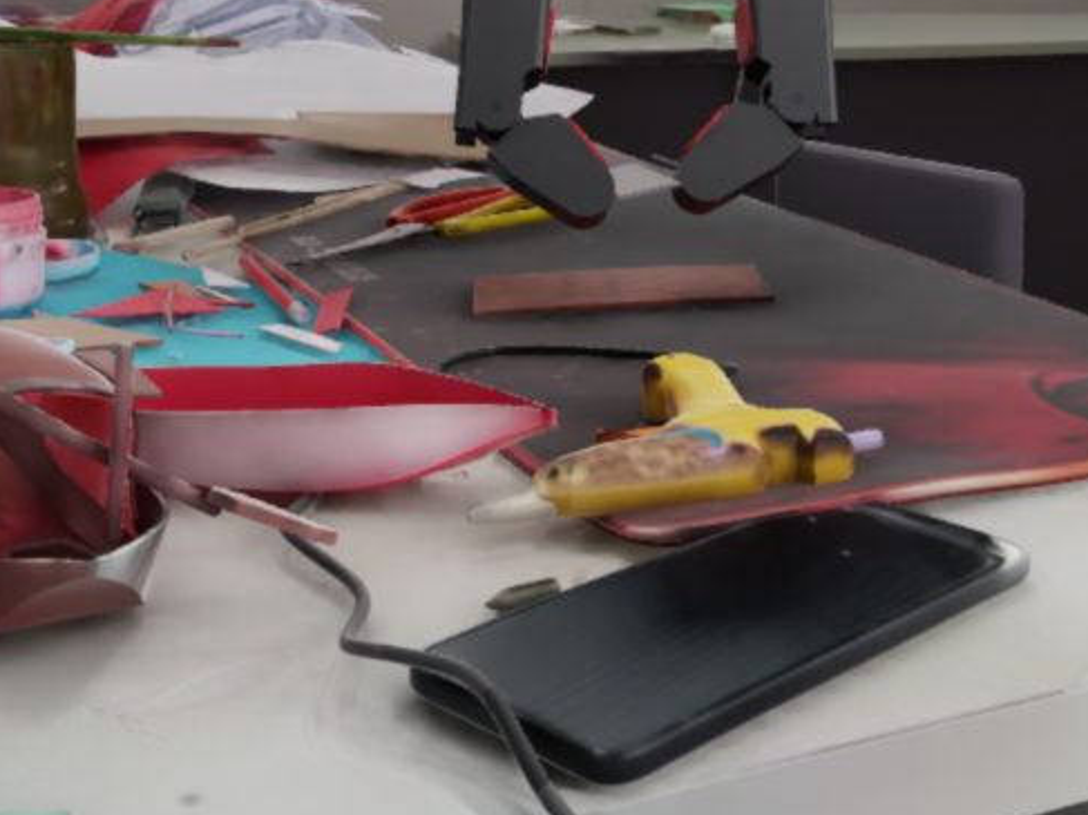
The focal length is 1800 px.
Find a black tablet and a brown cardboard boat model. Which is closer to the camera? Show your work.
Black tablet: at (653, 691), depth ≈ 43.6 cm
Brown cardboard boat model: at (36, 514), depth ≈ 56.9 cm
Compare the depths: 43.6 < 56.9
Answer: black tablet
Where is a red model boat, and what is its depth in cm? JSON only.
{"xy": [360, 432], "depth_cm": 58.2}
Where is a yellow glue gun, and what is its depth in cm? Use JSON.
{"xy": [800, 449], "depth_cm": 58.9}
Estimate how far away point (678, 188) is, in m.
0.80
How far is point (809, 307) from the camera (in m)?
0.84
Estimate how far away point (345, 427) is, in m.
0.58
